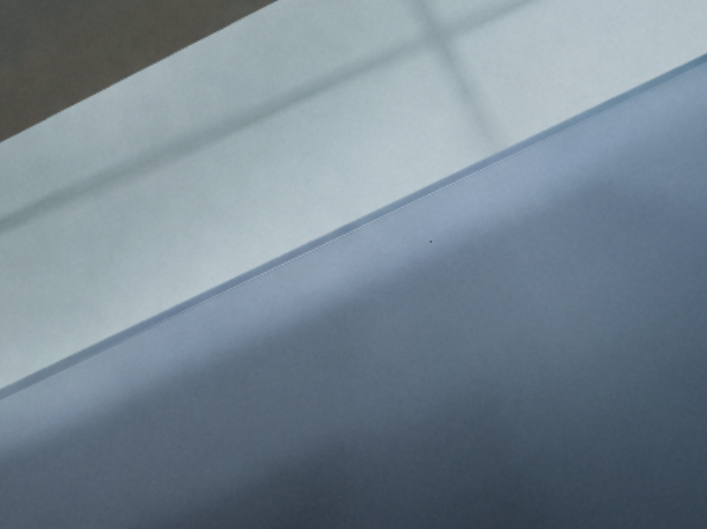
The depth of the point at (4, 17) is 230 millimetres.
Along the camera's viewing axis, the point at (30, 114) is 249 millimetres out.
From the look of it, the point at (165, 20) is 243 millimetres from the camera.
From the point at (28, 121) to the point at (4, 17) it is 22 millimetres.
